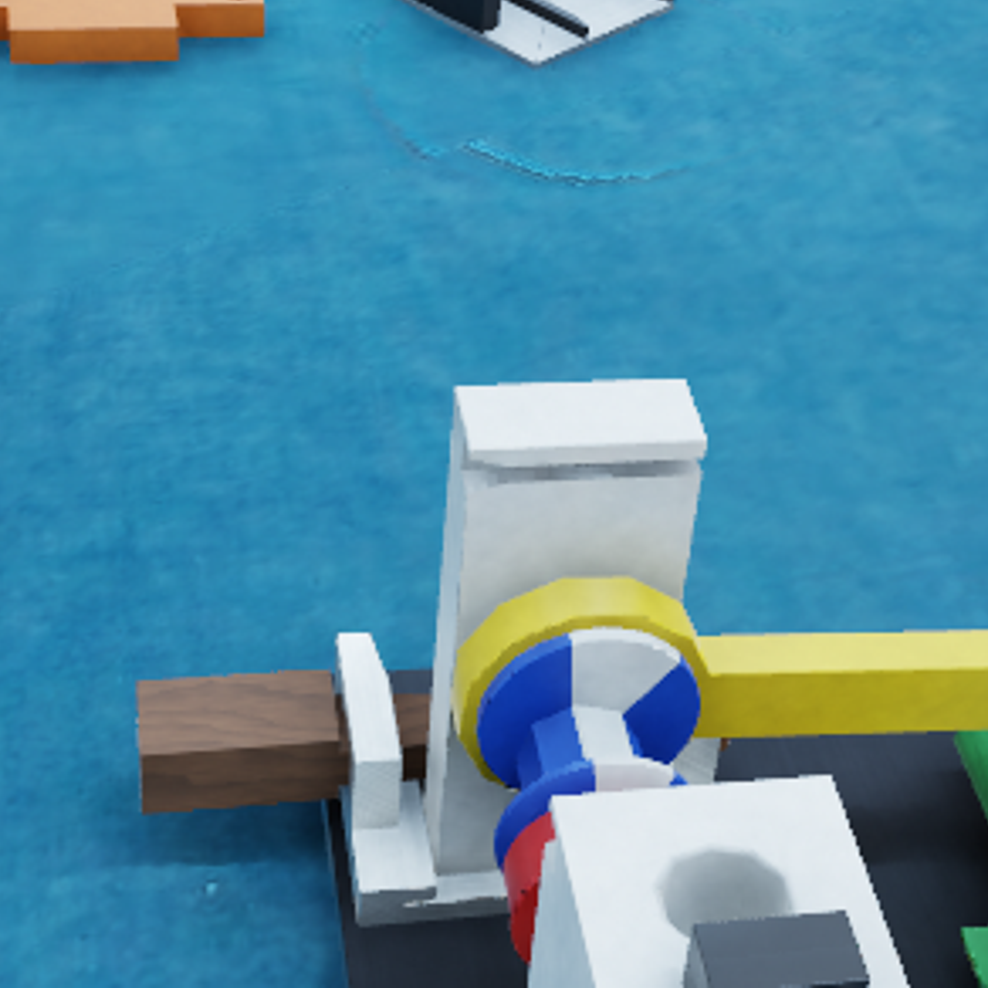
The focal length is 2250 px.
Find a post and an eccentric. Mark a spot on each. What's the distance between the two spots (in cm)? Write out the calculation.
Post: at (576, 495), depth ≈ 37.7 cm
Eccentric: at (559, 698), depth ≈ 38.3 cm
Gap in the image plane ≈ 3.5 cm
Depth gap = 38.3 - 37.7 = 0.6 cm
Straight-line distance = √(gap in the image plane² + depth gap²) = √(3.5² + 0.6²) = 3.6 cm
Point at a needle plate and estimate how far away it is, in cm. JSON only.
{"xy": [580, 11], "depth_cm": 74.8}
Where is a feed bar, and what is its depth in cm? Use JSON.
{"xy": [214, 8], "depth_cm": 70.6}
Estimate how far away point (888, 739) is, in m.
0.476
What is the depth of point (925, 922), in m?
0.436
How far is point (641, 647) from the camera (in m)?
0.380
